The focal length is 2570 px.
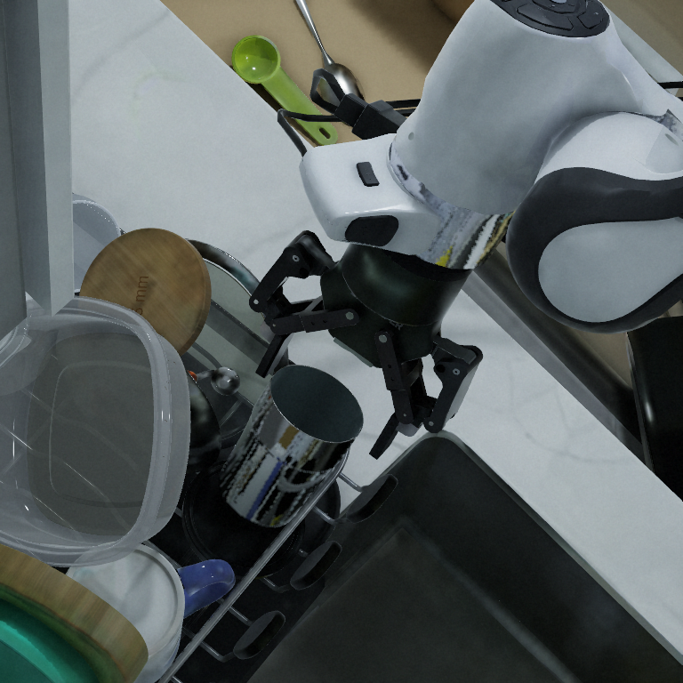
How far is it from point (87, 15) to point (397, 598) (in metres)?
0.521

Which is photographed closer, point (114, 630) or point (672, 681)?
point (114, 630)

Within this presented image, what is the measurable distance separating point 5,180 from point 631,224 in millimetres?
353

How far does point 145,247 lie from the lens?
67.08 inches

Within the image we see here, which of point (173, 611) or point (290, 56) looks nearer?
point (173, 611)

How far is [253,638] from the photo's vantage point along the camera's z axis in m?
1.659

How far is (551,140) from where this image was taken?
4.930ft

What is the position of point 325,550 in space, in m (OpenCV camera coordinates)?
(-0.011, 0.136, 1.680)

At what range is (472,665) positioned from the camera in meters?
2.037

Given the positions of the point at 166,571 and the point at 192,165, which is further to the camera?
the point at 192,165

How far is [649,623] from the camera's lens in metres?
1.818

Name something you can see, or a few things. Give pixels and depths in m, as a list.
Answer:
- green spoon [262, 67]: 2.158 m
- metal cup [277, 467]: 1.671 m

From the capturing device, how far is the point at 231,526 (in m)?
1.726

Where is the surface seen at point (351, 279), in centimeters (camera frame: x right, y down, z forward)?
(0.6, -3.8, 158.6)

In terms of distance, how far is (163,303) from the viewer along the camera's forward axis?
5.540 feet

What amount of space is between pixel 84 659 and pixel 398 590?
0.514 m

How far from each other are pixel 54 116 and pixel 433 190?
36.0 cm

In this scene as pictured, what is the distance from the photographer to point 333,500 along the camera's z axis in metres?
1.814
